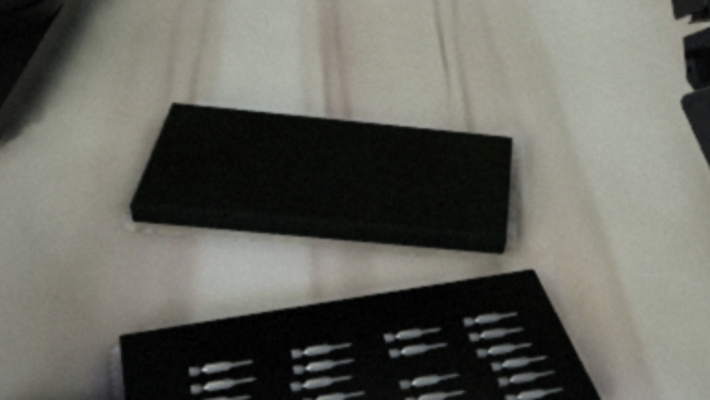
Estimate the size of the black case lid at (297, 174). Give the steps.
True span ≈ 14.3 cm
Opposite edges: (146, 161), (510, 194)
Span in the image = sqrt((510 - 146)^2 + (194 - 161)^2) = 365 px
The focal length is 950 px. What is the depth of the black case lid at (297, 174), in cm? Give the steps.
Distance from the camera = focal length * true span / span in the image = 950 * 14.3 / 365 = 37.2 cm
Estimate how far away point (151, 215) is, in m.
0.355
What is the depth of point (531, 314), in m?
0.337
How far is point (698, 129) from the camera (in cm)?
33.6
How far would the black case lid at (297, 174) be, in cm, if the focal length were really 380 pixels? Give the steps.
Distance from the camera = focal length * true span / span in the image = 380 * 14.3 / 365 = 14.9 cm
